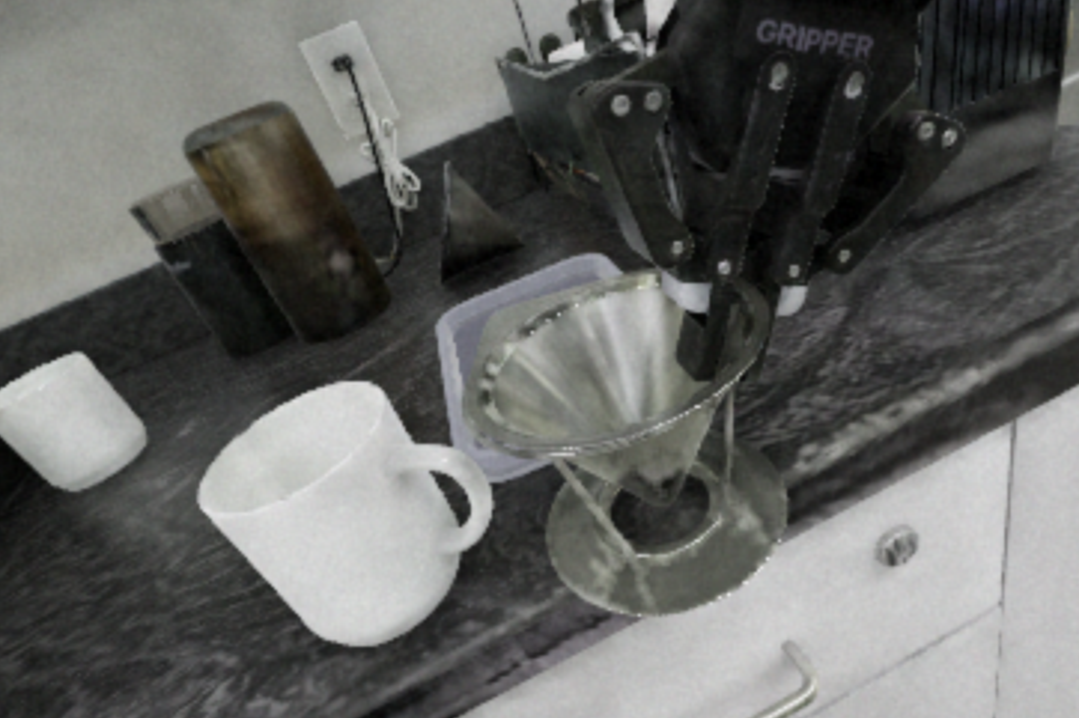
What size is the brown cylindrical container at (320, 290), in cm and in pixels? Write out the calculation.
Physical size ≈ 19.2 cm
Edges: (238, 131), (349, 333)
Apparent size = √((349 − 238)² + (333 − 131)²) = 230 px
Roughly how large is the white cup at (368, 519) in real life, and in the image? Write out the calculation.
Physical size ≈ 11.2 cm
Edges: (265, 417), (444, 595)
Apparent size = √((444 − 265)² + (595 − 417)²) = 252 px
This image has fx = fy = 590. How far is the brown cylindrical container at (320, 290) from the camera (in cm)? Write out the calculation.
Depth = focal length × physical size / apparent size = 590 × 19.2 / 230 = 49.3 cm
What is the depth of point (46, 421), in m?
0.45
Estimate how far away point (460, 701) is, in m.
0.25
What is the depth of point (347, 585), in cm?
22.7
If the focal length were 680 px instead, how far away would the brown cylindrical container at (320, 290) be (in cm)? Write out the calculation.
Depth = focal length × physical size / apparent size = 680 × 19.2 / 230 = 56.8 cm
